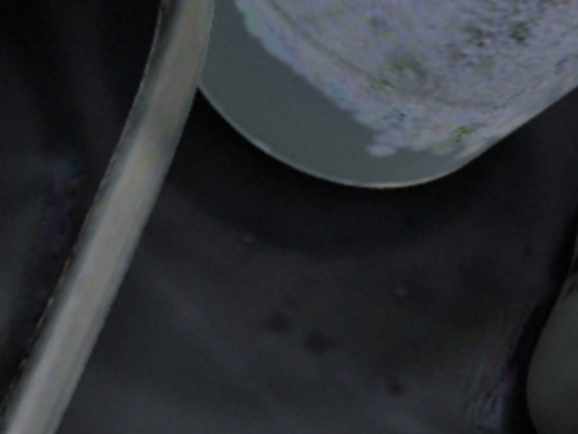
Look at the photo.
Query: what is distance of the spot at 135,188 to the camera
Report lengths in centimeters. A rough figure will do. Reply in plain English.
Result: 19 cm, roughly.
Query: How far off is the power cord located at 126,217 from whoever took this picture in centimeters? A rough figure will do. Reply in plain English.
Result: 19 cm.
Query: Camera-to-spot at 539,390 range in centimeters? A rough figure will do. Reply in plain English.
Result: Roughly 25 cm from the viewpoint.
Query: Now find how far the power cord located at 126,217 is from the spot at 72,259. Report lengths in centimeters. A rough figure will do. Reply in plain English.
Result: They're about 1 cm apart.
